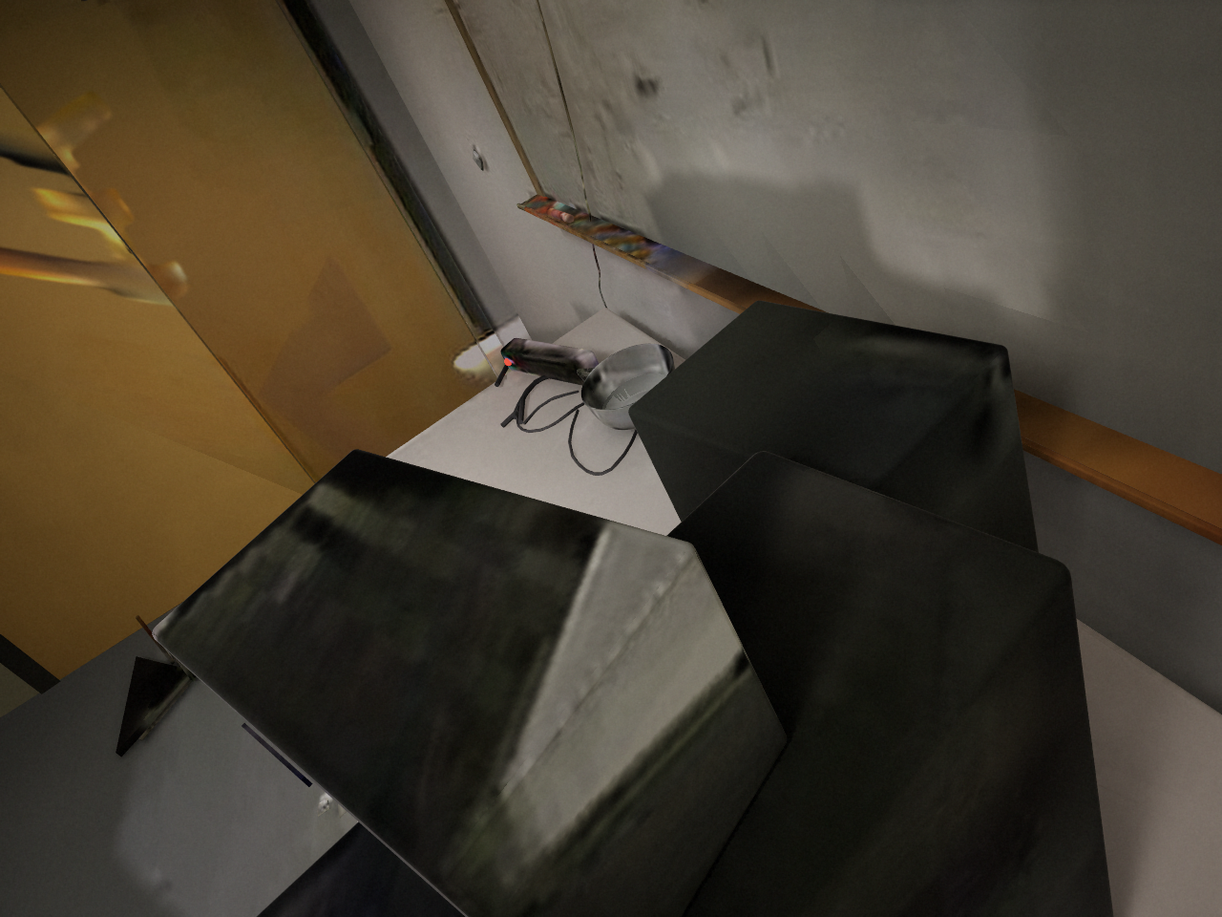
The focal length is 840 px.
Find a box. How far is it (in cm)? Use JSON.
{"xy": [591, 681], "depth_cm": 25.8}
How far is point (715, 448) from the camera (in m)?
0.589
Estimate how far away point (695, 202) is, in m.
1.120
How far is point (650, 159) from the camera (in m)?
1.166
